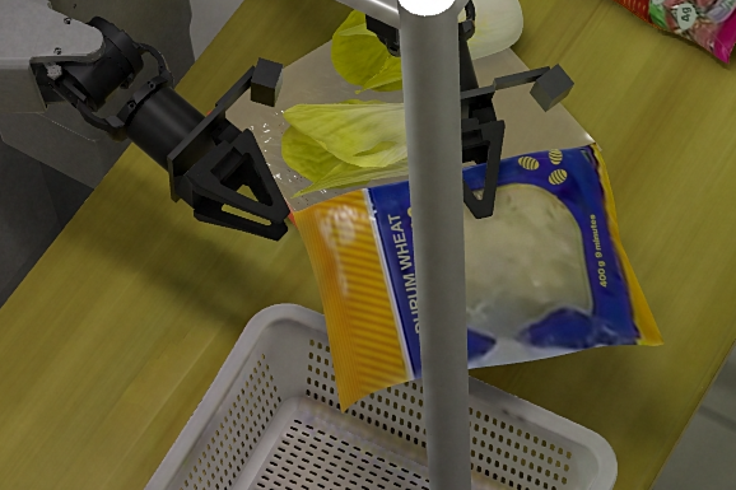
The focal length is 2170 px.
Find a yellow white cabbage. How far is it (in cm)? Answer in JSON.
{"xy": [348, 159], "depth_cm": 197.6}
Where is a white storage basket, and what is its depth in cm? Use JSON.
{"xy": [283, 327], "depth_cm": 188.2}
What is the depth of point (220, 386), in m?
1.839
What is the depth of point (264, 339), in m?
1.874
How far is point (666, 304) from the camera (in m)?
1.978
